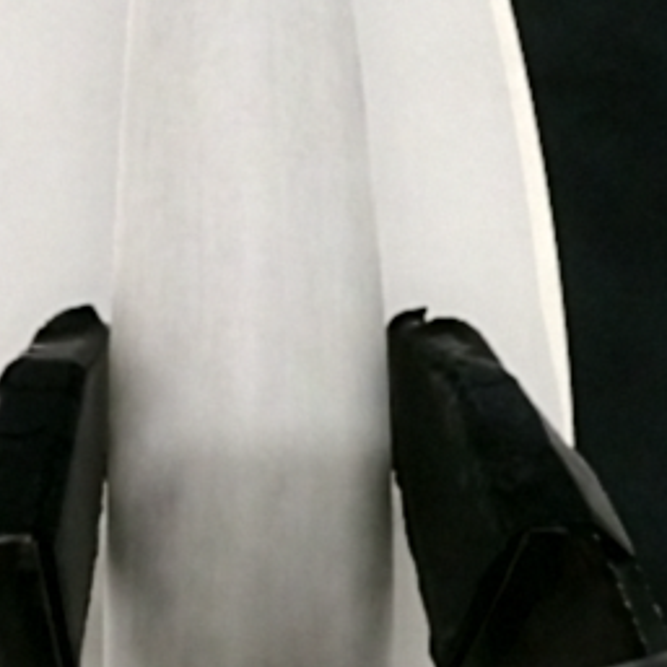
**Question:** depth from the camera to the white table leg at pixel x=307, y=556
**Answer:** 80 millimetres

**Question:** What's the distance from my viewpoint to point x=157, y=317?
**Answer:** 85 millimetres

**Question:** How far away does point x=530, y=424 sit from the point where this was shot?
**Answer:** 75 millimetres

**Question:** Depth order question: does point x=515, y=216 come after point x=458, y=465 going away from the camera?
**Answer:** Yes

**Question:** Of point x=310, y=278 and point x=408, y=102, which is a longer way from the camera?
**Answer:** Point x=408, y=102

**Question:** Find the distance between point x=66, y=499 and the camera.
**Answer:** 61 millimetres

